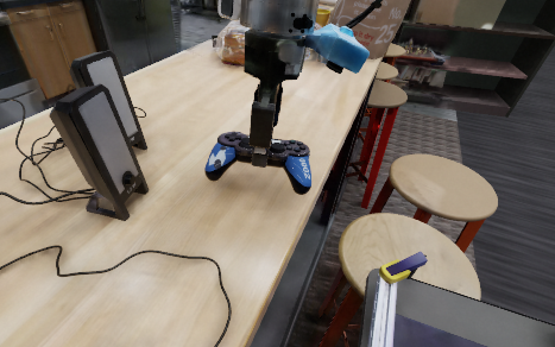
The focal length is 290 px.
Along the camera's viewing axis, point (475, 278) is 74.6 cm out.
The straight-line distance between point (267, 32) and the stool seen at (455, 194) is 91.3 cm.
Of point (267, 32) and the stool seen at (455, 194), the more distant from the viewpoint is the stool seen at (455, 194).
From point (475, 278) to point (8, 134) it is 105.8 cm.
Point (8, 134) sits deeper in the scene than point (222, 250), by 14.6 cm.
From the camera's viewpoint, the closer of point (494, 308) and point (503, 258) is point (494, 308).
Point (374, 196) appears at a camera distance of 195.5 cm.
